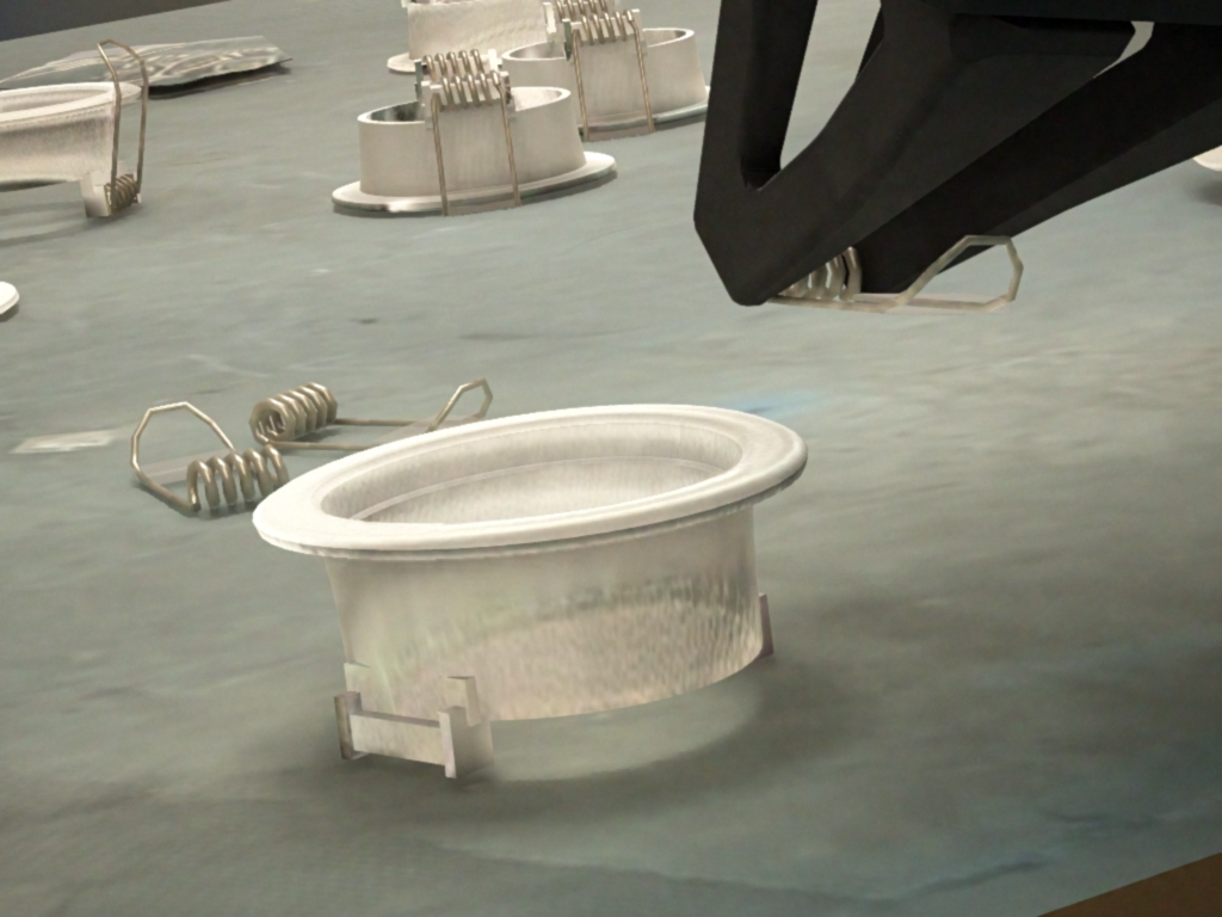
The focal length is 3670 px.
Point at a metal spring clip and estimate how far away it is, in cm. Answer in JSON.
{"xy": [276, 407], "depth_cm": 56.2}
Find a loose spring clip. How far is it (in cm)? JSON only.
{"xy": [797, 294], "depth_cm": 43.7}
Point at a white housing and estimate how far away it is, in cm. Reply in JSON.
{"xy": [517, 597], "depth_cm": 37.9}
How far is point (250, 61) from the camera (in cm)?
108.5
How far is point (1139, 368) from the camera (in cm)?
54.3
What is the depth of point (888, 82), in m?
0.385
